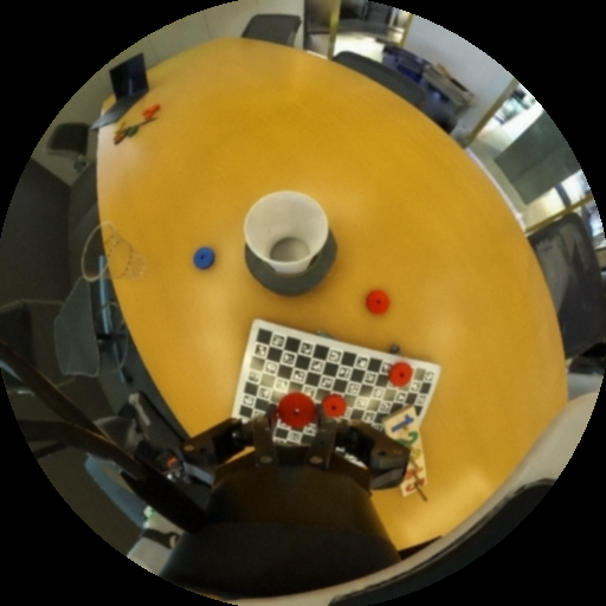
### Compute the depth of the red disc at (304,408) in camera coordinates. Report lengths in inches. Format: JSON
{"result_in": 7}

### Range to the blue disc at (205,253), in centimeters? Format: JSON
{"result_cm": 31}

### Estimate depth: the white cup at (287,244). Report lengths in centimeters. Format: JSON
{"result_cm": 31}

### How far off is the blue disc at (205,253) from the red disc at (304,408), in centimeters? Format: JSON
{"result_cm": 27}

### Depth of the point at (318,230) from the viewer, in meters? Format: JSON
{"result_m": 0.24}

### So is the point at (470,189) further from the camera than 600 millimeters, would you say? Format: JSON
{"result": false}

